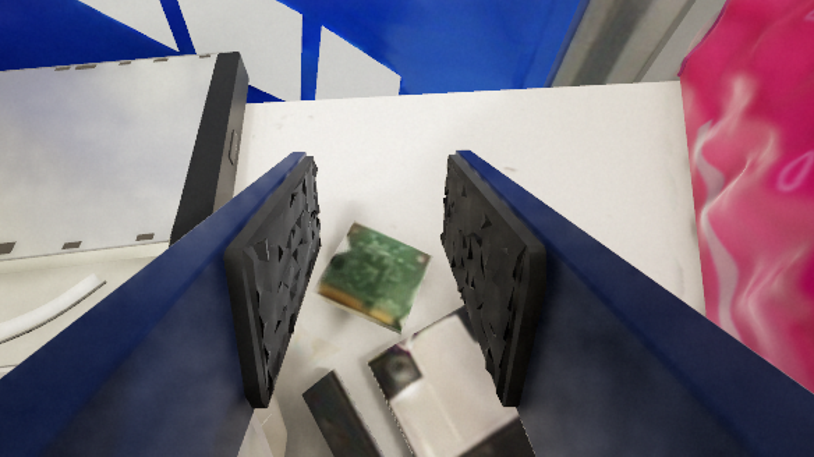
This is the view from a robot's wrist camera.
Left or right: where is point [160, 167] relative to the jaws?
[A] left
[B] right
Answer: A
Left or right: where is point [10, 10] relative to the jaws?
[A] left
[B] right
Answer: A
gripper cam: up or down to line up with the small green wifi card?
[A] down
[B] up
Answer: A
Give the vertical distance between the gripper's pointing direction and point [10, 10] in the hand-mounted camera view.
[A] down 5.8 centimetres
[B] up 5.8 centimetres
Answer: B
